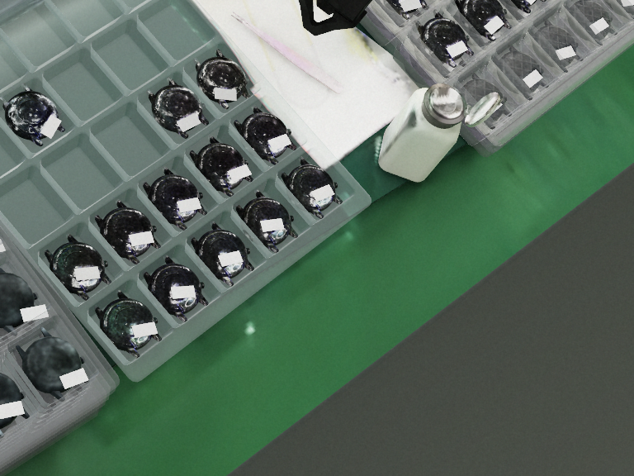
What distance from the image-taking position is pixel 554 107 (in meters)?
1.662

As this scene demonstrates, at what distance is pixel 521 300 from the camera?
0.565 meters

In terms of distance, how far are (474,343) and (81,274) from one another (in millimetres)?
889

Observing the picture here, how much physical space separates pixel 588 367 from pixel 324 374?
35.65 inches

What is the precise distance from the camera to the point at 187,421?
55.22 inches

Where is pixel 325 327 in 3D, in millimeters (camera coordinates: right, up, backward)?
(7, -77, -1480)

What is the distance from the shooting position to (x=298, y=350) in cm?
146.2

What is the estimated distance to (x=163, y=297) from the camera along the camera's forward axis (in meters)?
1.424

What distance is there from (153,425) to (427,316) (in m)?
0.273

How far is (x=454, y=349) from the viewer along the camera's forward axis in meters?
0.549

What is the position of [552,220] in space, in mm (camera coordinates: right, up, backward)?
(219, 16, -1605)

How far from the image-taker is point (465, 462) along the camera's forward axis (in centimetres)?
53.3

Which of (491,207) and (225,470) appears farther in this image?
(491,207)

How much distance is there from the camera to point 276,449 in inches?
20.24

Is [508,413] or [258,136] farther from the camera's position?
[258,136]

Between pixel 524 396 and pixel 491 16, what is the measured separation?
109.7 cm
